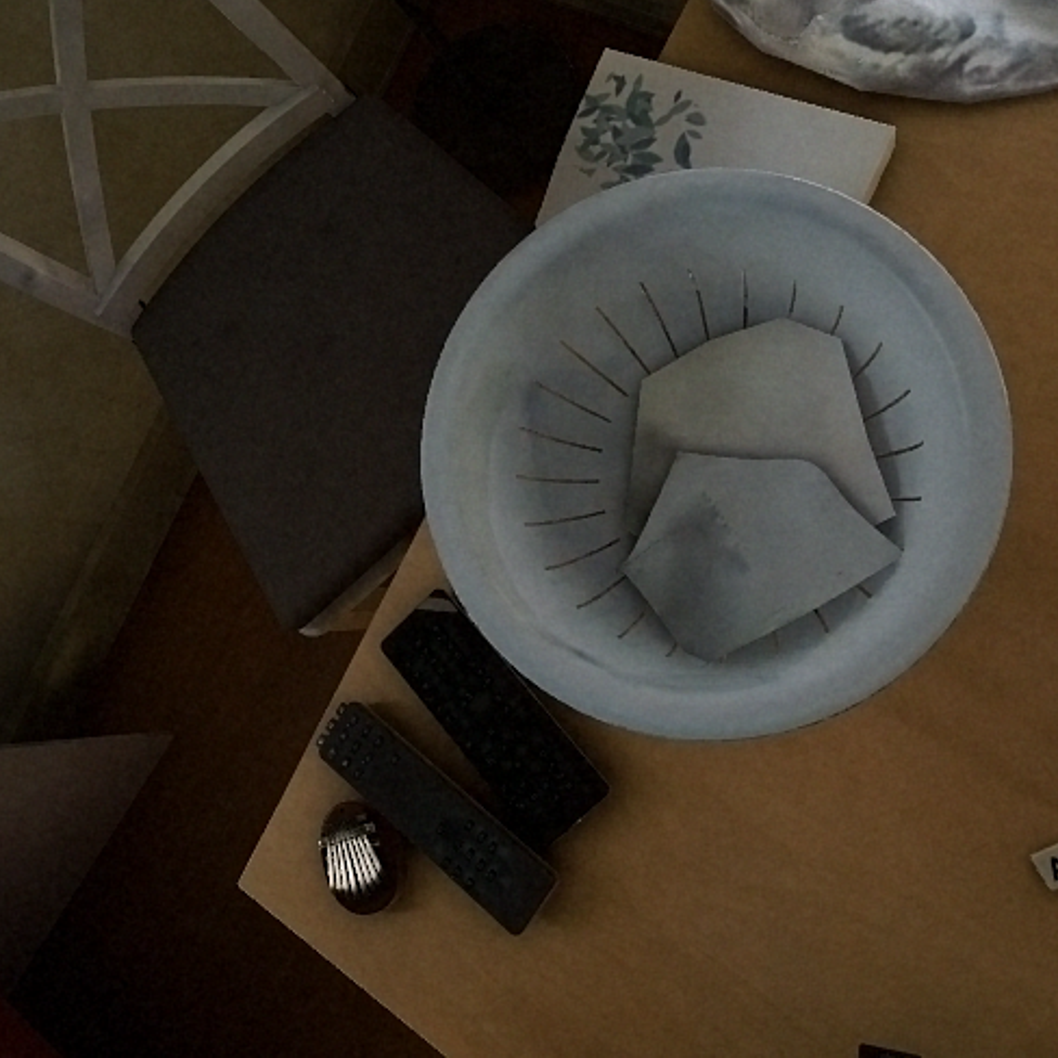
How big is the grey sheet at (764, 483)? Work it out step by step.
Real span ≈ 14.3 cm
Edge pixels: (624, 528), (871, 450)
Apparent span = √((871 − 624)² + (528 − 450)²) = 259 px
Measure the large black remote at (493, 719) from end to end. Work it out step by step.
Real span ≈ 15.8 cm
Edge pixels: (407, 616), (578, 821)
Apparent span = √((578 − 407)² + (821 − 616)²) = 267 px
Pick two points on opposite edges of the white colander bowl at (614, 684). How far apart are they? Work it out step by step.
Real span ≈ 26.4 cm
Edge pixels: (421, 454), (1011, 454)
Apparent span = 1011 − 421 = 590 px
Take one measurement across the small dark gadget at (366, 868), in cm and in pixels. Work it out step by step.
Real span ≈ 6.8 cm
Edge pixels: (344, 802), (380, 910)
Apparent span = √((380 − 344)² + (910 − 802)²) = 114 px
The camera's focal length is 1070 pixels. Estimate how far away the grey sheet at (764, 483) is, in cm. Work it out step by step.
Depth = focal length × real span / apparent span = 1070 × 14.3 / 259 = 59.1 cm
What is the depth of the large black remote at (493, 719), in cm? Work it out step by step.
Depth = focal length × real span / apparent span = 1070 × 15.8 / 267 = 63.3 cm
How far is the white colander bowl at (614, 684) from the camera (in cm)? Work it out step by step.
Depth = focal length × real span / apparent span = 1070 × 26.4 / 590 = 47.9 cm
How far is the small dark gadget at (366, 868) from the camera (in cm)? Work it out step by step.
Depth = focal length × real span / apparent span = 1070 × 6.8 / 114 = 63.8 cm
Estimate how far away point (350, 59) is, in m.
1.532
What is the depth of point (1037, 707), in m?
0.561
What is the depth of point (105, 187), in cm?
128.2
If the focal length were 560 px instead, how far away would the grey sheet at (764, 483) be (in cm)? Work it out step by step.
Depth = focal length × real span / apparent span = 560 × 14.3 / 259 = 30.9 cm
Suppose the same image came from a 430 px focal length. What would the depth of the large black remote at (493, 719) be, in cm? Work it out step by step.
Depth = focal length × real span / apparent span = 430 × 15.8 / 267 = 25.4 cm
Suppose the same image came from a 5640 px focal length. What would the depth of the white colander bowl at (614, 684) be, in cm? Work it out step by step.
Depth = focal length × real span / apparent span = 5640 × 26.4 / 590 = 252.4 cm
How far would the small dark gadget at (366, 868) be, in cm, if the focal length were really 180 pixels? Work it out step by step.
Depth = focal length × real span / apparent span = 180 × 6.8 / 114 = 10.7 cm
